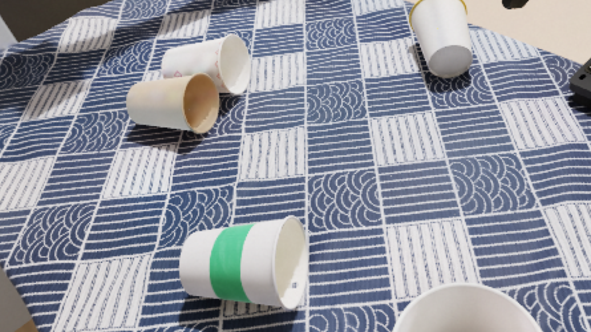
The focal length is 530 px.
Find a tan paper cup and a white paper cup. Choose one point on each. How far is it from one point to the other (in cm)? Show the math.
Tan paper cup: pixel (194, 113), depth ≈ 66.0 cm
White paper cup: pixel (253, 275), depth ≈ 42.0 cm
Gap in the image plane ≈ 17.7 cm
Depth gap = 66.0 − 42.0 = 24.0 cm
Total distance = √(gap in the image plane² + depth gap²) = √(17.7² + 24.0²) = 29.8 cm
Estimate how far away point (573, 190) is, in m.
0.511
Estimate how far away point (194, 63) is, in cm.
65.0
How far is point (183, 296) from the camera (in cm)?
47.8
